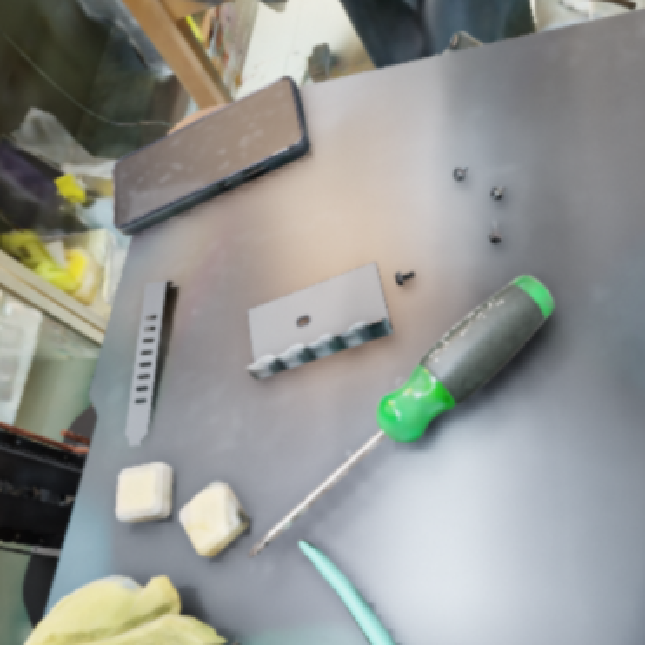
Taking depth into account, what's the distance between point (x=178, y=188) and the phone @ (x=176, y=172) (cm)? 1.7cm
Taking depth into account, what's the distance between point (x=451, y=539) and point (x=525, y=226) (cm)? 18.5cm
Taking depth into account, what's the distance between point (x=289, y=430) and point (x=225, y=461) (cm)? 4.6cm
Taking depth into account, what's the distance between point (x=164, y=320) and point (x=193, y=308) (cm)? 2.5cm
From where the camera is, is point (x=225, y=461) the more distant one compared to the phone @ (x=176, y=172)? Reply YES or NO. NO
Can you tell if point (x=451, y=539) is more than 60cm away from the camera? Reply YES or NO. NO
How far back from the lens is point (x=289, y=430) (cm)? 32.6cm
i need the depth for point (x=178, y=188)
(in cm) 44.9cm
